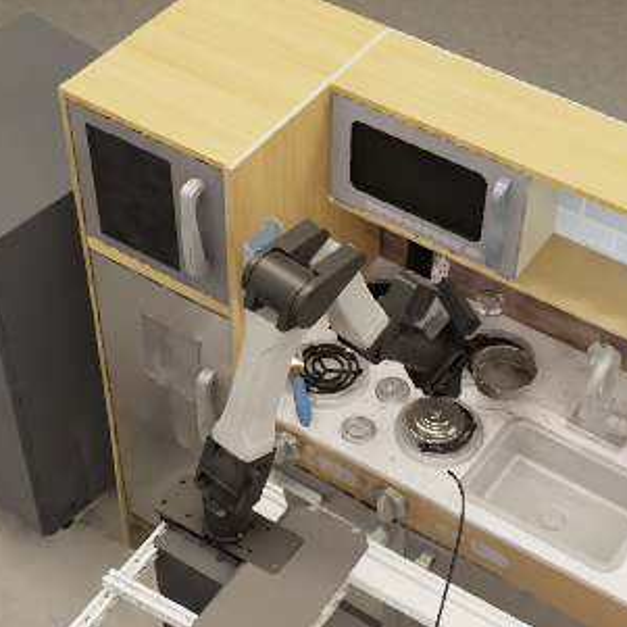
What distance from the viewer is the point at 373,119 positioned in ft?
6.37

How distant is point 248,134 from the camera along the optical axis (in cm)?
186.5

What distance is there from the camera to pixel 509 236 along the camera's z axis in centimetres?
192.3

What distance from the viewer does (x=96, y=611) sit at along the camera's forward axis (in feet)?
5.87

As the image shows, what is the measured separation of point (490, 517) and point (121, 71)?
807 mm

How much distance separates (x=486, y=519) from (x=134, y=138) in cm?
71.9

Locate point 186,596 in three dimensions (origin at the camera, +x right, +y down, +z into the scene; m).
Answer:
(-0.170, 0.380, 1.896)

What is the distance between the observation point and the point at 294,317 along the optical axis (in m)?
1.63

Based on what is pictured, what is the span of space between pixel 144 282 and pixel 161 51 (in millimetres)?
342

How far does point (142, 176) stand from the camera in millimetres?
1941

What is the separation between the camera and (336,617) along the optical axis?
238.5cm

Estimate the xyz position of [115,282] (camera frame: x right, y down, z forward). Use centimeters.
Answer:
(-29.8, -4.7, 215.1)

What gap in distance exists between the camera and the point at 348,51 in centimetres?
199.7
